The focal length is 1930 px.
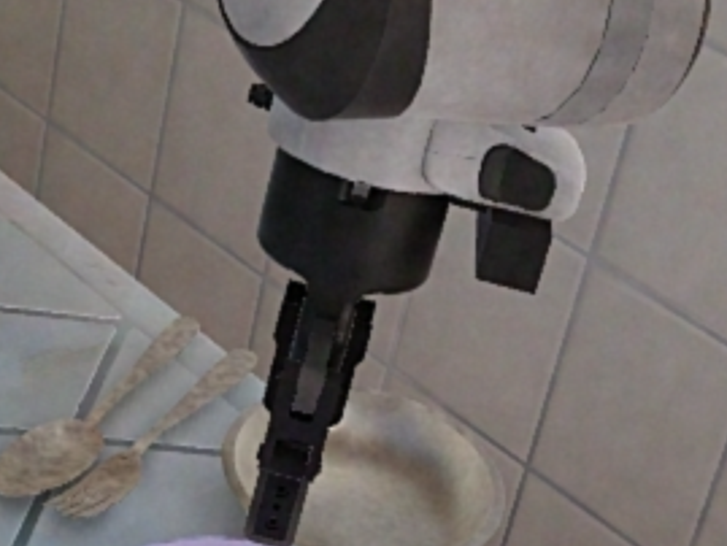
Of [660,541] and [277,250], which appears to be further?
[660,541]

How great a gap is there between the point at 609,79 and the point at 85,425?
44.4 cm

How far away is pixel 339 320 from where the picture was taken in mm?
780

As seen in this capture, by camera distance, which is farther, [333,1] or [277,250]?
[277,250]

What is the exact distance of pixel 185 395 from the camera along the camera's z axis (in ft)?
3.455

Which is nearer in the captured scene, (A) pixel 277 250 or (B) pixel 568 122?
(B) pixel 568 122

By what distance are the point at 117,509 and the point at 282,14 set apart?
421 millimetres

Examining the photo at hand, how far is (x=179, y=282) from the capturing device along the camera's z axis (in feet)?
7.554

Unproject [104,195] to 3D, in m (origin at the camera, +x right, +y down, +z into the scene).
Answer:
(-0.316, -0.094, 2.369)

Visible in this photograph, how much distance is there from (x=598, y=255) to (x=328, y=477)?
33.90 inches

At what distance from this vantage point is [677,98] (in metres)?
1.732

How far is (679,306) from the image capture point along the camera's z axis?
5.855 ft

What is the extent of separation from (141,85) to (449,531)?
1.349m

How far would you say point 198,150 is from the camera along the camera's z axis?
7.293 feet

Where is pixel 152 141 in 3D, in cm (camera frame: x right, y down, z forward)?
(-24.7, -15.4, 227.9)

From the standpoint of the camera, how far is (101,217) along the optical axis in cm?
238.3

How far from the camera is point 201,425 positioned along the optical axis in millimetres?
1042
